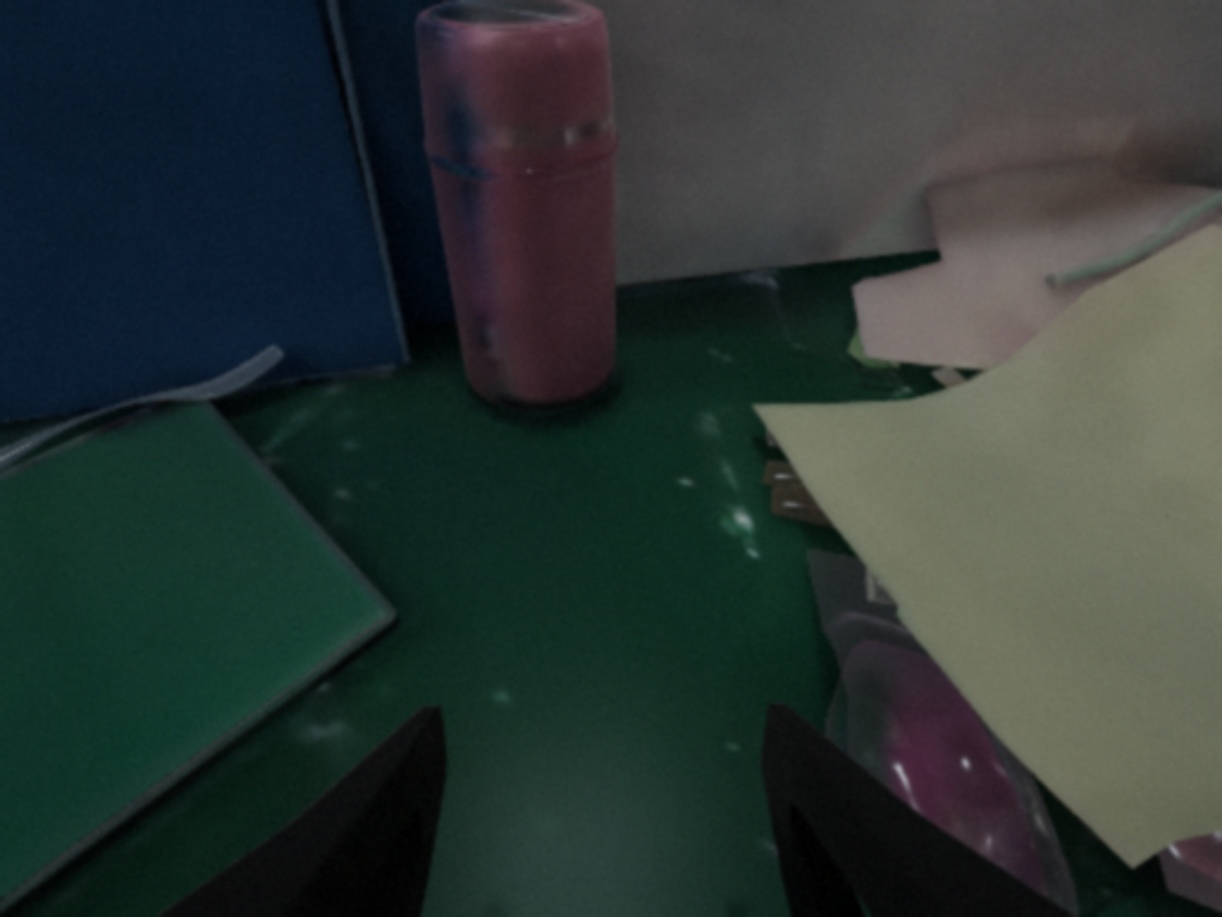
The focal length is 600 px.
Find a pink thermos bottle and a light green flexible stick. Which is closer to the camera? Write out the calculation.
Pink thermos bottle: at (535, 349), depth ≈ 25.0 cm
Light green flexible stick: at (1161, 232), depth ≈ 33.6 cm
Compare the depths: 25.0 < 33.6
Answer: pink thermos bottle
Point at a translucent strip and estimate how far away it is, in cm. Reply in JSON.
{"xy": [8, 454], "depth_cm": 24.1}
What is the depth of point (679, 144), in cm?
30.0
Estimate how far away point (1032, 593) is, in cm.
19.2
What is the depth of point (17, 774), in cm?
15.9
